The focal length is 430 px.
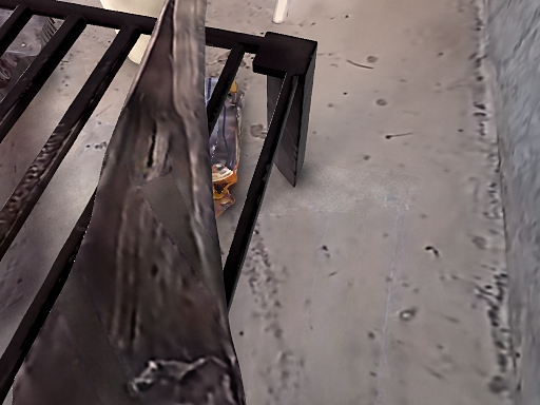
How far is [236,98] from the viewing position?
0.48 metres

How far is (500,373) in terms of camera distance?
0.34 m

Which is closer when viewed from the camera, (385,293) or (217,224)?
(385,293)

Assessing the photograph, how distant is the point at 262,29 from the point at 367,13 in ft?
0.47

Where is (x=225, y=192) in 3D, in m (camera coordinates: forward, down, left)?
(0.420, -0.010, 0.044)

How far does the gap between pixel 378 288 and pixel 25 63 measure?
41.2 cm

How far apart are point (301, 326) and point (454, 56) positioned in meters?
0.39

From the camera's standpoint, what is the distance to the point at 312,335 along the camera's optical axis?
1.167 ft

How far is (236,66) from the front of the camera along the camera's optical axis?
30.6 centimetres

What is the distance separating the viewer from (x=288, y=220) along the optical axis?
410 millimetres

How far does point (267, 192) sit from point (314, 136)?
8.7 cm

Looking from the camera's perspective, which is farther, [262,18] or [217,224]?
[262,18]

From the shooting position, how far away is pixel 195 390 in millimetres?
168

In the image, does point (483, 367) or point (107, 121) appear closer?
point (483, 367)

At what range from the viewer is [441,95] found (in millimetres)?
493

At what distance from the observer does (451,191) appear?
42.8 centimetres

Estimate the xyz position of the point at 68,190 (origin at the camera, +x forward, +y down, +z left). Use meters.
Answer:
(0.424, -0.012, 0.201)

